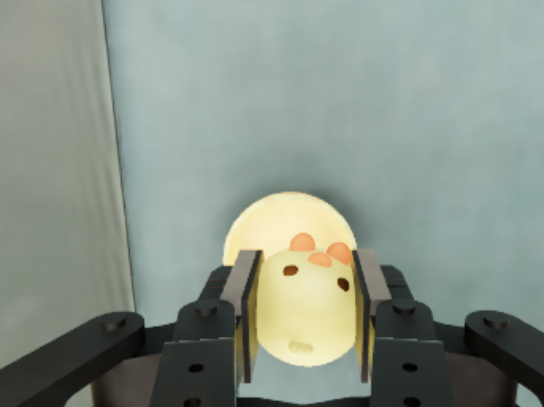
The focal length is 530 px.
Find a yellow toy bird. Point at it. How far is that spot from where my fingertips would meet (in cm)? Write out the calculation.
Where the fingertips would meet: at (307, 289), depth ≈ 15.4 cm
Yellow toy bird: at (292, 282), depth ≈ 13.8 cm
Ahead = object depth − fingertip depth = 13.8 − 15.4 = -1.6 cm
Right of the fingertips ≈ -0.3 cm
Down from the fingertips ≈ -0.4 cm
Distance = √(ahead² + right² + down²) = √((-1.6)² + (-0.3)² + (-0.4)²) = 1.7 cm
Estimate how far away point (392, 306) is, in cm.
11.4
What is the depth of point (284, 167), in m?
0.193
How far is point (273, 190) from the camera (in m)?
0.196
